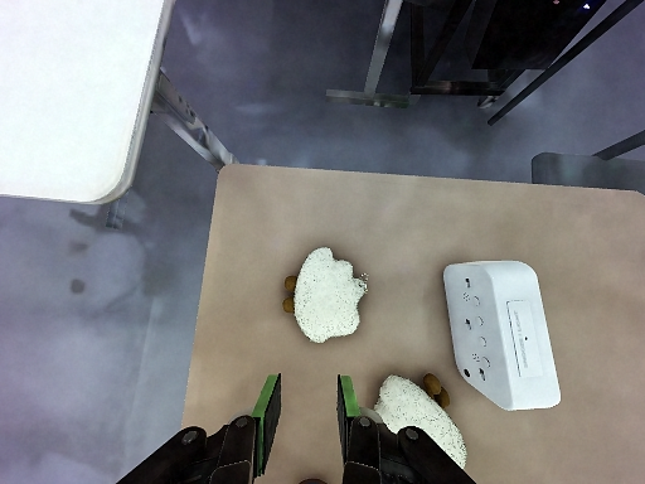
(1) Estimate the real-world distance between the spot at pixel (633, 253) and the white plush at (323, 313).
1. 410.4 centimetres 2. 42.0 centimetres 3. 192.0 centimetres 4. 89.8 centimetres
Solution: 2.
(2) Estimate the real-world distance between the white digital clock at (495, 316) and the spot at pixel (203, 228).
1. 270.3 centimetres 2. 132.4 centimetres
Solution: 2.
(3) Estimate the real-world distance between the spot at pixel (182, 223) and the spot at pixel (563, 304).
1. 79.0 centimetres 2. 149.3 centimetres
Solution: 2.
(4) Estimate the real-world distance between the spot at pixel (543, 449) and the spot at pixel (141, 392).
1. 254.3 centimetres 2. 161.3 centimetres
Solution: 2.
